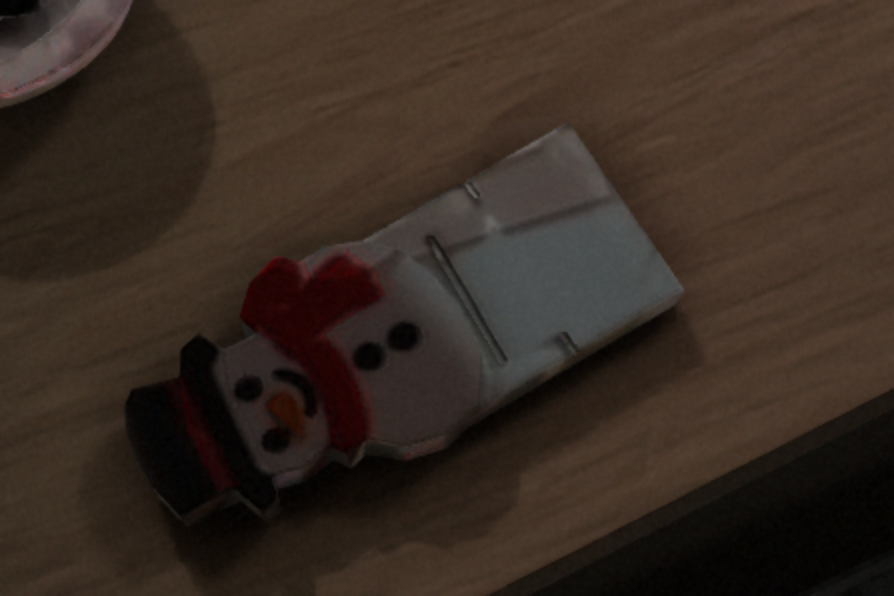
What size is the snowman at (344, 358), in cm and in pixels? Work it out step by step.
Actual size: about 8.1 cm
Edges: (134, 455), (639, 224)
Apparent size = sqrt((639 - 134)^2 + (455 - 224)^2) = 555 px
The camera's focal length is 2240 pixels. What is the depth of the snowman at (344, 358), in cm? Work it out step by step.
Depth = focal length * actual size / apparent size = 2240 * 8.1 / 555 = 32.7 cm
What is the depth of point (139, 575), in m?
0.324
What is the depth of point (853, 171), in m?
0.340
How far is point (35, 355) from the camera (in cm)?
33.4
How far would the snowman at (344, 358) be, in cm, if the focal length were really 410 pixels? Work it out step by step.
Depth = focal length * actual size / apparent size = 410 * 8.1 / 555 = 6.0 cm
